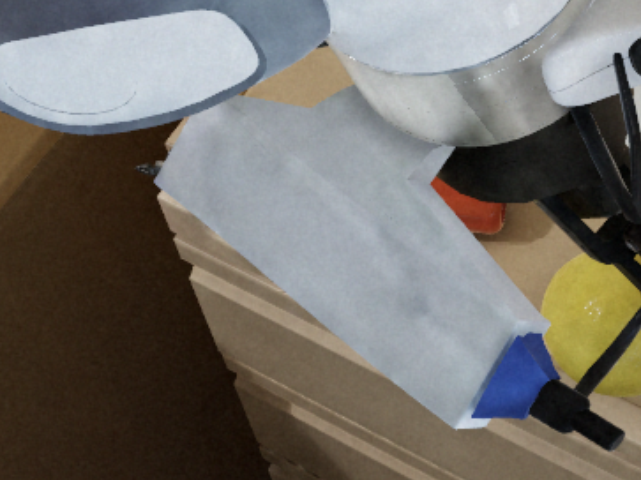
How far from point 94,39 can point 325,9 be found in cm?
5.8

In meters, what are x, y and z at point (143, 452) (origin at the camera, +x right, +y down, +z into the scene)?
(-0.129, 0.156, 1.122)

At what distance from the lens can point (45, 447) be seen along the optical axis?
0.99 m

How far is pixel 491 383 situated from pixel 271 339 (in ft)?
1.57

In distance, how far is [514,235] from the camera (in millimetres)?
748

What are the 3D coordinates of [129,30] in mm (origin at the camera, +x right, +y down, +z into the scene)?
(-44, -49, 354)

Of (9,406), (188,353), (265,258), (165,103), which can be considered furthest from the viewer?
(188,353)

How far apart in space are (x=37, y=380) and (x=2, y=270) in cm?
11.0

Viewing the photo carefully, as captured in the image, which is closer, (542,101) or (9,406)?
(542,101)

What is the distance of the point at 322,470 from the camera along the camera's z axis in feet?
3.44

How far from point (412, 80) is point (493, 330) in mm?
72

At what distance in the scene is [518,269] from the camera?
0.74m

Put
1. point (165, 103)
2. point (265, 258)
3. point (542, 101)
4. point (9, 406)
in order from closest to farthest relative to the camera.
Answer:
point (165, 103) → point (542, 101) → point (265, 258) → point (9, 406)

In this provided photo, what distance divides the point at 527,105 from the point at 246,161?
0.09 meters

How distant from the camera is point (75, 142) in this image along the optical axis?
0.87m

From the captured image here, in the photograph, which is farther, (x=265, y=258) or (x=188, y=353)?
(x=188, y=353)

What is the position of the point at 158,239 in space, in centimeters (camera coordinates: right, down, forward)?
(-10.7, -0.1, 100.2)

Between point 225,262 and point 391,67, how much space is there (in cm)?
43.7

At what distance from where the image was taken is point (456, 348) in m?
0.42

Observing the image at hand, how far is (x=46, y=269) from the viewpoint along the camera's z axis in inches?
35.42

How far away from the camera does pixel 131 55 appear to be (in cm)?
36.4

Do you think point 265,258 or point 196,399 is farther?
point 196,399

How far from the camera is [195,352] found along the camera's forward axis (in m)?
1.12
